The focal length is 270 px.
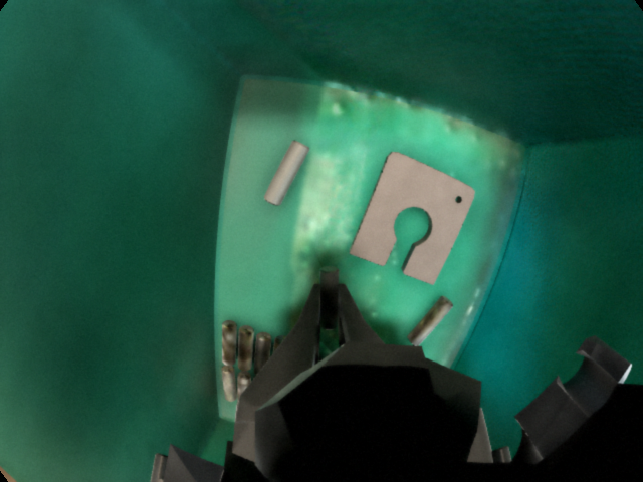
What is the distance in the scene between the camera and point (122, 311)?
0.246ft

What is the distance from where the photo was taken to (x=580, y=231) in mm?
78

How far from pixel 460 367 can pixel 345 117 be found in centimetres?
16.7

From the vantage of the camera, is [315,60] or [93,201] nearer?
[93,201]

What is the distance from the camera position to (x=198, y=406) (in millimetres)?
148

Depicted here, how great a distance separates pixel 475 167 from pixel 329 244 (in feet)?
0.296

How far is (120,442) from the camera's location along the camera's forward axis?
0.067 m

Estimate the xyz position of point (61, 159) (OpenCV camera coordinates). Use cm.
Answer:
(-6.2, -2.0, 4.2)

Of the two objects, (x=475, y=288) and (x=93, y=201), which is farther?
(x=475, y=288)

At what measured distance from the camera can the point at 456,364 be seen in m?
0.156

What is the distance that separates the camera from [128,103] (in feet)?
0.192

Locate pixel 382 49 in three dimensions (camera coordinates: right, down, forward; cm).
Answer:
(2.1, -6.5, 7.6)

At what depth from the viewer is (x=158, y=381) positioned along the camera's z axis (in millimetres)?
100

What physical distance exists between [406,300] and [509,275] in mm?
62

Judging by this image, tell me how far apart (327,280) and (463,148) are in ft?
0.324

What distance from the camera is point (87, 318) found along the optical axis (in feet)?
0.191

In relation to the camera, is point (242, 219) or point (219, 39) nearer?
point (219, 39)
